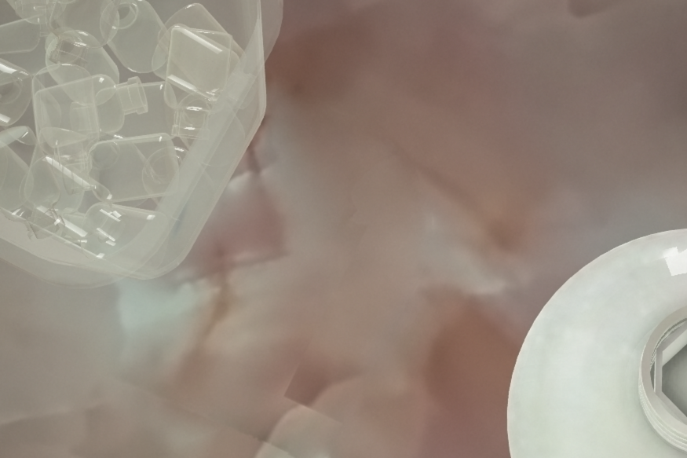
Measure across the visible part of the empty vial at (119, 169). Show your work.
Physical size: about 2.0 cm
Edges: (116, 139), (124, 201)
Apparent size = sqrt((124 - 116)^2 + (201 - 139)^2) = 63 px
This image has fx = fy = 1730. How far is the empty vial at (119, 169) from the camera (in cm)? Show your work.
Distance from the camera = focal length * physical size / apparent size = 1730 * 2.0 / 63 = 54.9 cm
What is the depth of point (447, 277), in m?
0.60
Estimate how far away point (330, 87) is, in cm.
62.1
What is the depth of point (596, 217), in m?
0.60
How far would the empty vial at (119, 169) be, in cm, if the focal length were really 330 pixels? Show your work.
Distance from the camera = focal length * physical size / apparent size = 330 * 2.0 / 63 = 10.5 cm
